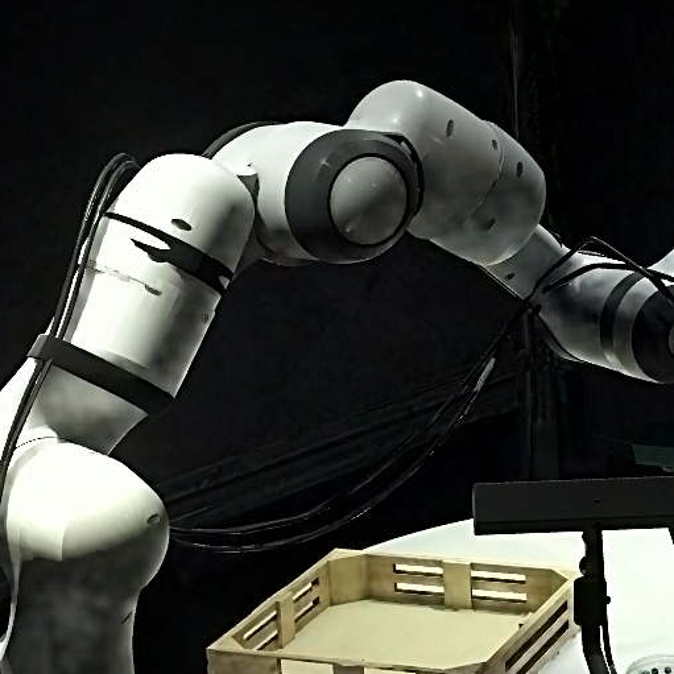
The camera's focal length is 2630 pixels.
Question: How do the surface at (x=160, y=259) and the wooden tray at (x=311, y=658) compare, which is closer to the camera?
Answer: The surface at (x=160, y=259)

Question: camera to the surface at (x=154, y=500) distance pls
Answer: About 1.94 m

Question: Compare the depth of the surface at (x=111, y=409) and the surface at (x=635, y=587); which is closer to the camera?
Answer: The surface at (x=111, y=409)

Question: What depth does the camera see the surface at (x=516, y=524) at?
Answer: About 1.87 m

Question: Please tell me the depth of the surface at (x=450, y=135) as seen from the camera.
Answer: About 2.12 m

